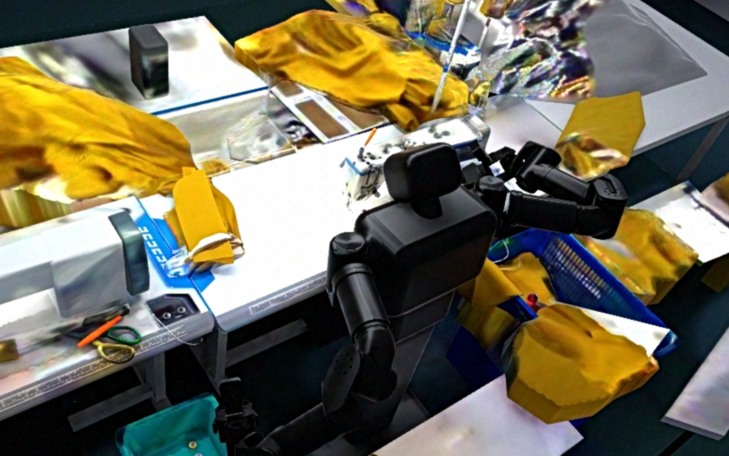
> How much distance separates the camera from the spot at pixel x=352, y=79? Answer in m. Return JSON.
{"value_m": 2.68}
> Which has more distance from the camera: the spot at pixel x=600, y=174 or the spot at pixel x=110, y=157? Return JSON.
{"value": "spot at pixel x=600, y=174"}
> Which one is more distant from the lens: the spot at pixel x=155, y=169 or the spot at pixel x=580, y=184? Return JSON.
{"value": "spot at pixel x=155, y=169"}
> The spot at pixel x=461, y=421 — depth? Answer in m. Return JSON.
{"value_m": 2.08}
